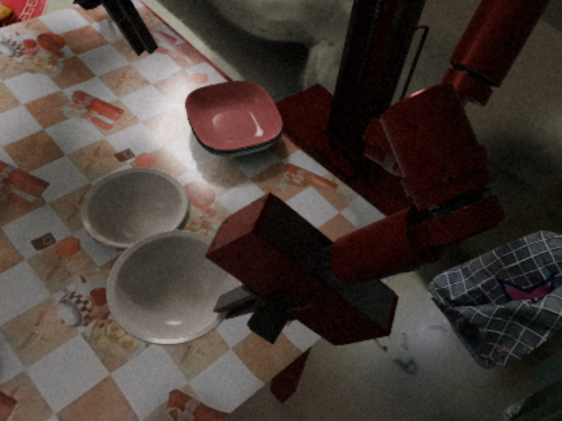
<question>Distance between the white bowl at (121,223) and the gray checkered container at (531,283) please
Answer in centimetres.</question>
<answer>92.6 centimeters.</answer>
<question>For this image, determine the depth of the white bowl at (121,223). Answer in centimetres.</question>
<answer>72.2 centimeters.</answer>
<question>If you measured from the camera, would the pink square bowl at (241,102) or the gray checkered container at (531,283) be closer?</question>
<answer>The pink square bowl.</answer>
